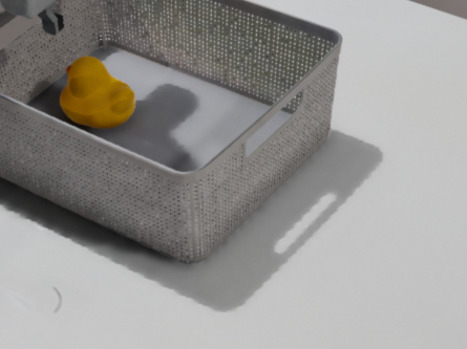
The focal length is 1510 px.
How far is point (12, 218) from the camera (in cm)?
156.0
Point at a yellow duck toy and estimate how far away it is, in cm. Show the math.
Pixel: (113, 101)
Opposite edges: (67, 73), (122, 122)
Span in pixels = √((122 − 67)² + (122 − 73)²) = 74 px
Physical span ≈ 8.1 cm
Distance = focal length × physical span ÷ span in pixels = 1510 × 8.1 ÷ 74 = 165.3 cm
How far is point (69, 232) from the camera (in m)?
1.535
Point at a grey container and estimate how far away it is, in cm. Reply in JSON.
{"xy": [210, 142], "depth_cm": 162.5}
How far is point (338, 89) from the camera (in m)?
1.685
